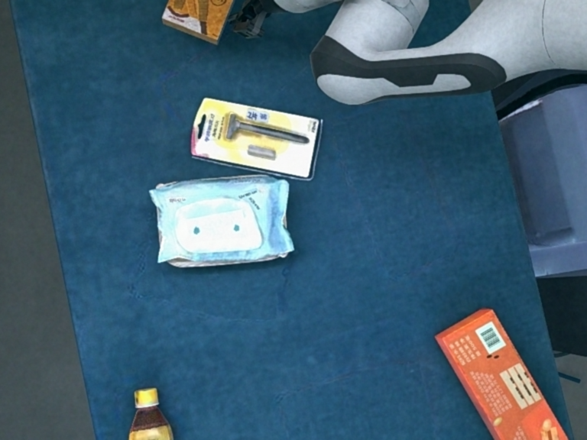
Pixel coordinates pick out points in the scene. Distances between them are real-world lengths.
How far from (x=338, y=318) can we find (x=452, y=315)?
176 mm

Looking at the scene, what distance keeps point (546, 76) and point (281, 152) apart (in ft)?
1.76

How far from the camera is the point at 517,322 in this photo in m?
1.25

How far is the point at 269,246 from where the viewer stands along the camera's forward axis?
1172 millimetres

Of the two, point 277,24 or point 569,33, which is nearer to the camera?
point 569,33

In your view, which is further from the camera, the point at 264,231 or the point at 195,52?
the point at 195,52

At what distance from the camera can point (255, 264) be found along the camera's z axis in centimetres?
124.1

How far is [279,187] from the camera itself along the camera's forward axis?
1182 mm

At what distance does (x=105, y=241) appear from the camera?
123.5 cm

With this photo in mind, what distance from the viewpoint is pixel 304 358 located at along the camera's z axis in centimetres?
123.1

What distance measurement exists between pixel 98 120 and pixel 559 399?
32.63 inches

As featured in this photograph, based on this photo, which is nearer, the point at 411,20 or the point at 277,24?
the point at 411,20

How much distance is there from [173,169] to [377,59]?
1.464 ft

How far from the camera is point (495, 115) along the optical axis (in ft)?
4.19

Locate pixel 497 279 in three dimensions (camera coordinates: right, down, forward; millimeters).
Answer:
(317, 92, 1253)

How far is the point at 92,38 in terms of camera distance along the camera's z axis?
1.26 meters

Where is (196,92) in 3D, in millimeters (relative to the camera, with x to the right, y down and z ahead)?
(-151, -200, 1262)
